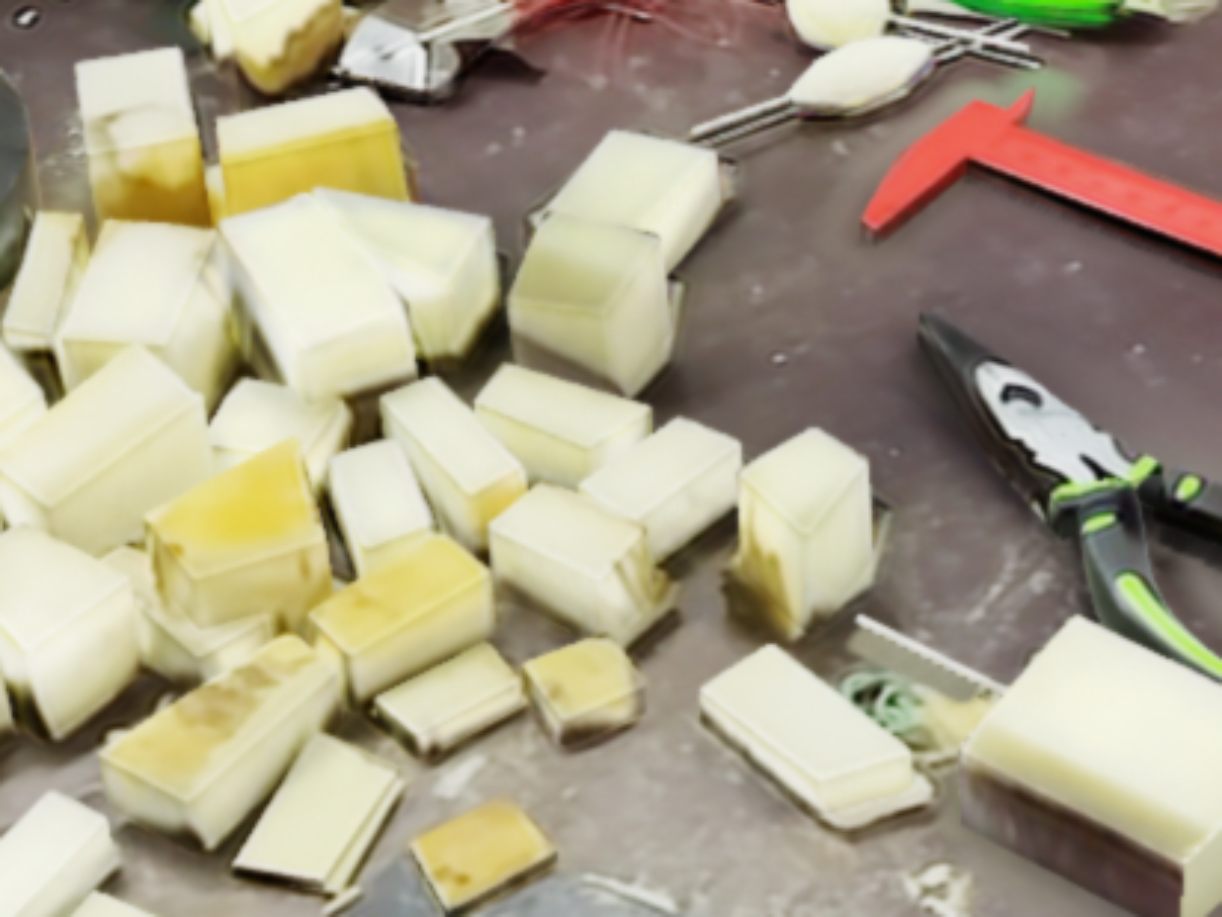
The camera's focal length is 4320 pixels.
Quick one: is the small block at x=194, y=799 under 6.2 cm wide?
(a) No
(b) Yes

b

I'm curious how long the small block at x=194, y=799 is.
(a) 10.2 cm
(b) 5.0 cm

b

